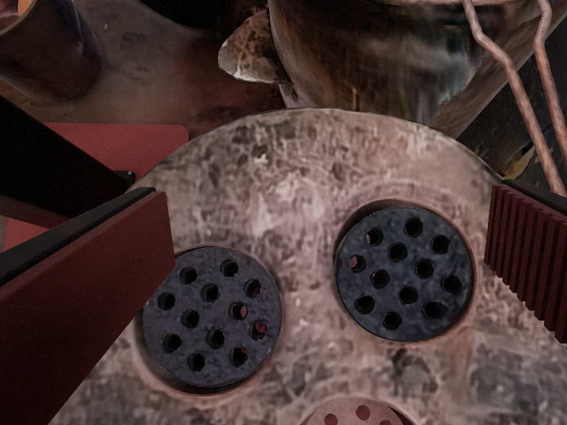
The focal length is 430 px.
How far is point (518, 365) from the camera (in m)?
0.289
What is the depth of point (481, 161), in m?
0.322
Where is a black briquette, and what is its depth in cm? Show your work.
Pixel: (436, 273)
Edge pixels: (354, 225), (451, 322)
Span in the image = √((451 - 354)² + (322 - 225)²) = 137 px
Actual span ≈ 10.0 cm
Depth = focal length · actual span / span in the image = 430 · 10.0 / 137 = 31.4 cm
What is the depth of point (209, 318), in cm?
31.1
